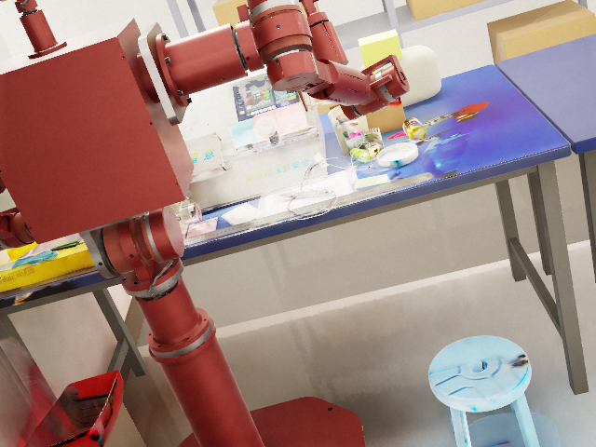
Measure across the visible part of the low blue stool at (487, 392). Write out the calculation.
Physical size ~ 20.1 cm
Endpoints: (438, 398), (525, 389)
Size in the image = sqrt((525 - 438)**2 + (398 - 389)**2) = 87 px
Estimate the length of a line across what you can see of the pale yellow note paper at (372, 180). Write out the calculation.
Physical size ~ 8.2 cm
Endpoints: (354, 184), (387, 177)
Size in the image = sqrt((387 - 354)**2 + (184 - 177)**2) = 34 px
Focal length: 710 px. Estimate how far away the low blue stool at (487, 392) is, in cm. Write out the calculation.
Depth = focal length * physical size / size in the image = 710 * 20.1 / 87 = 164.0 cm
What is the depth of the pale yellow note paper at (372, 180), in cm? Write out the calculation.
Depth = focal length * physical size / size in the image = 710 * 8.2 / 34 = 171.2 cm
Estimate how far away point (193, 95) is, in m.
1.927
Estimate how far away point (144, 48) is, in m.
1.131
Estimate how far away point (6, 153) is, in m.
1.193
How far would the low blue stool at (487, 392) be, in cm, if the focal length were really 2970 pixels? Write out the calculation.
Depth = focal length * physical size / size in the image = 2970 * 20.1 / 87 = 686.2 cm
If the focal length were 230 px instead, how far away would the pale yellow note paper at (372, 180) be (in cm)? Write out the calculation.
Depth = focal length * physical size / size in the image = 230 * 8.2 / 34 = 55.5 cm
